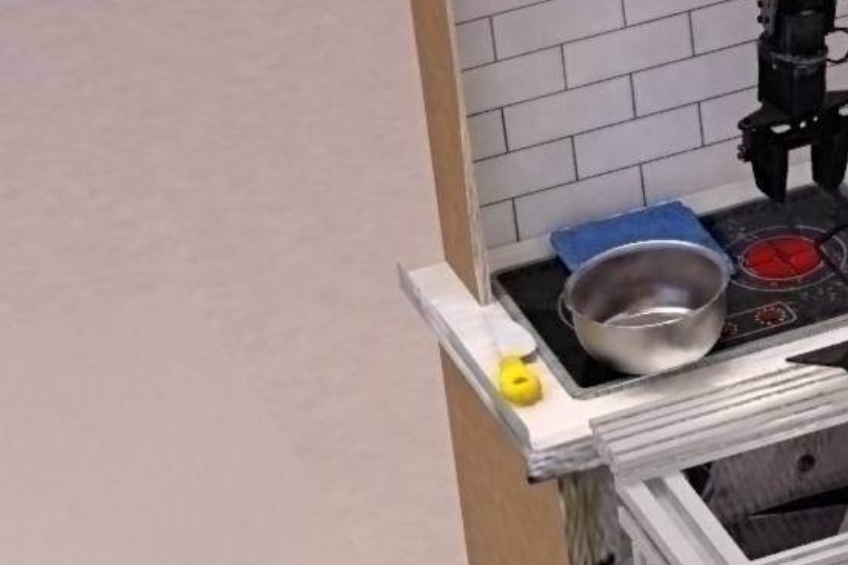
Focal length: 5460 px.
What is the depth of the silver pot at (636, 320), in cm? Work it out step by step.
True size ≈ 11.0 cm
Edge pixels: (566, 307), (726, 307)
Apparent size = 726 - 566 = 160 px
Depth = focal length × true size / apparent size = 5460 × 11.0 / 160 = 375.4 cm
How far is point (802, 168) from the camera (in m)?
3.98
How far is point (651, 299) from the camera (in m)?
3.81
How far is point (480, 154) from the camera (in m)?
3.88
